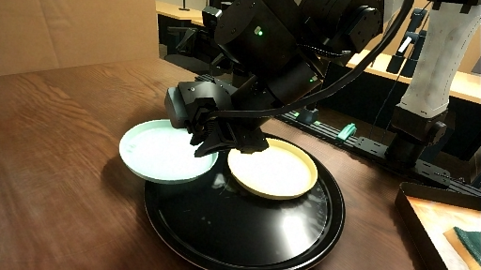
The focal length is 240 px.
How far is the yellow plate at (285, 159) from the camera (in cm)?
48.5
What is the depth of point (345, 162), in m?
0.566
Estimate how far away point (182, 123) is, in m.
0.251
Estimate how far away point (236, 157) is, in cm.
51.8
